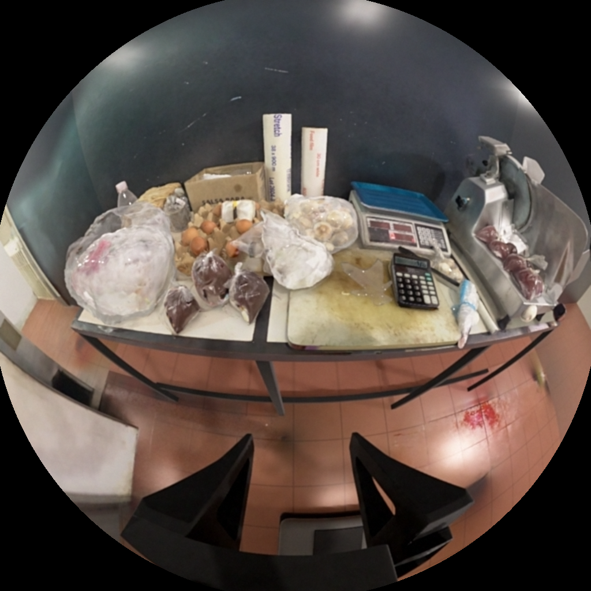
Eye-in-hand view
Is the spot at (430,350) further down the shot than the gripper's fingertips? No
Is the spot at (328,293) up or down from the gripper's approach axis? Up
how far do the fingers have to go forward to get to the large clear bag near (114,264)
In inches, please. 8.1 inches
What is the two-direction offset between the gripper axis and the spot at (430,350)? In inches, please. 11.2 inches right / 2.8 inches down
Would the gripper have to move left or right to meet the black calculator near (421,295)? Right
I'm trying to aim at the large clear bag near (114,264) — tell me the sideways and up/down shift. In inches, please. 13.5 inches left / 4.5 inches up
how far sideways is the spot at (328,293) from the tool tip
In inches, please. 2.6 inches right
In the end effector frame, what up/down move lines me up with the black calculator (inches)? 1.5 inches up
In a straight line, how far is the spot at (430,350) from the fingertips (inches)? 15.6 inches
